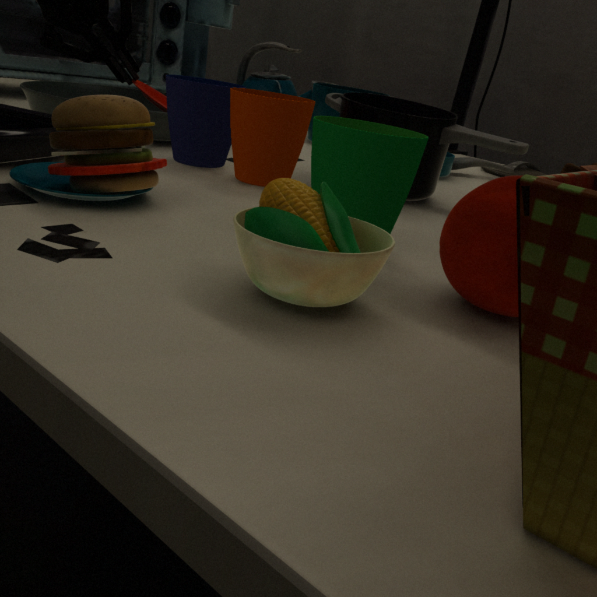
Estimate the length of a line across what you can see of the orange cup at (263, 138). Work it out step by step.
Real size ≈ 6.6 cm
Edges: (230, 133), (303, 145)
Apparent size = √((303 - 230)² + (145 - 133)²) = 74 px
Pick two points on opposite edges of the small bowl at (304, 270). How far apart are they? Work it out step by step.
Real size ≈ 7.0 cm
Edges: (239, 253), (382, 266)
Apparent size = √((382 - 239)² + (266 - 253)²) = 144 px
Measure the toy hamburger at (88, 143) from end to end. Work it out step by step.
Real size ≈ 6.7 cm
Edges: (50, 143), (152, 143)
Apparent size = 152 - 50 = 102 px
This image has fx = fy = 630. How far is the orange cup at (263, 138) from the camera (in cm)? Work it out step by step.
Depth = focal length · real size / apparent size = 630 · 6.6 / 74 = 56.2 cm
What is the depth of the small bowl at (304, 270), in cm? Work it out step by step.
Depth = focal length · real size / apparent size = 630 · 7.0 / 144 = 30.6 cm
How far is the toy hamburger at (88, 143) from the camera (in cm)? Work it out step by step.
Depth = focal length · real size / apparent size = 630 · 6.7 / 102 = 41.4 cm
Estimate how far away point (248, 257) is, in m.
0.30
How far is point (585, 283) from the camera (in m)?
0.15
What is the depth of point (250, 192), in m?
0.55
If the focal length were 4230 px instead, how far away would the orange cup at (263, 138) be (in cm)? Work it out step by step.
Depth = focal length · real size / apparent size = 4230 · 6.6 / 74 = 377.3 cm
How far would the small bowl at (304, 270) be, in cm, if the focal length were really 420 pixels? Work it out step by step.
Depth = focal length · real size / apparent size = 420 · 7.0 / 144 = 20.4 cm
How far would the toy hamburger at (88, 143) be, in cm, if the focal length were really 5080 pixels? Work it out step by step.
Depth = focal length · real size / apparent size = 5080 · 6.7 / 102 = 333.7 cm
